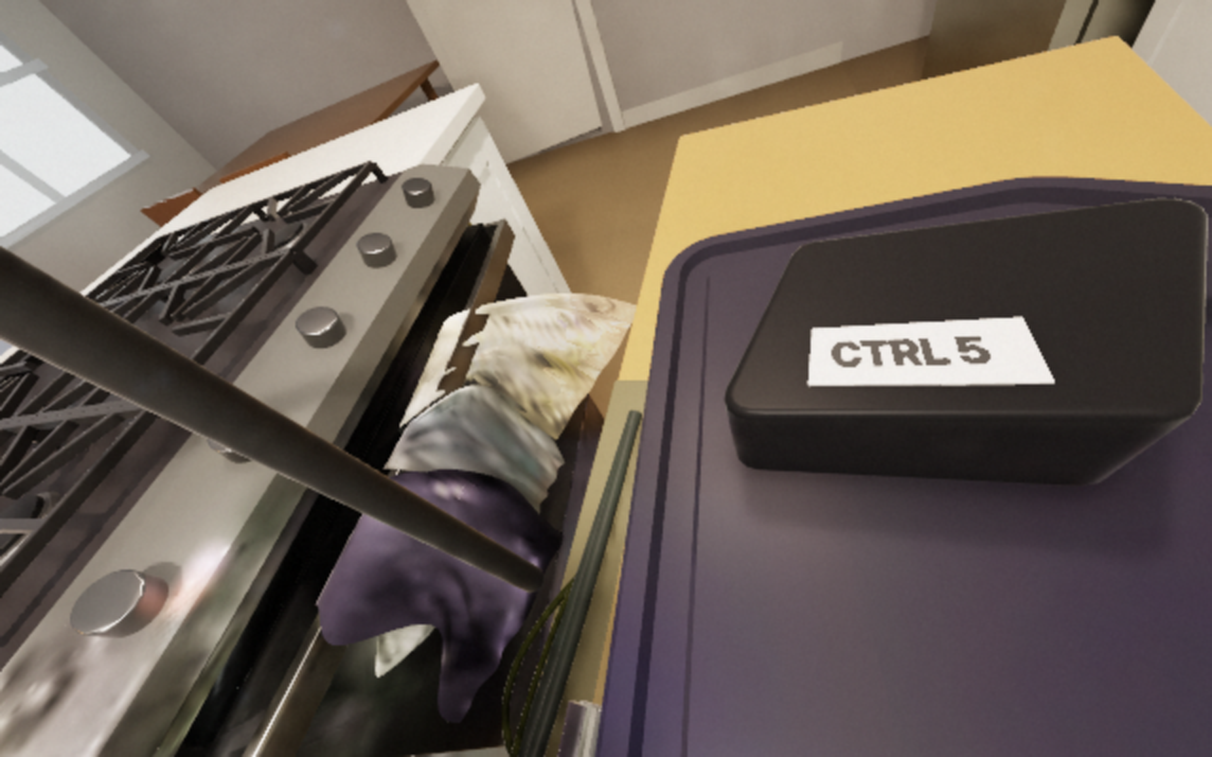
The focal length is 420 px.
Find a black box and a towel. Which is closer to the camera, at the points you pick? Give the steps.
Black box: pixel (959, 326), depth ~ 15.0 cm
Towel: pixel (517, 449), depth ~ 67.7 cm
Compare the depths: 15.0 < 67.7
Answer: black box
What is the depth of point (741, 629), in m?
0.164
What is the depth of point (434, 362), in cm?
54.6
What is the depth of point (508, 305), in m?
0.715
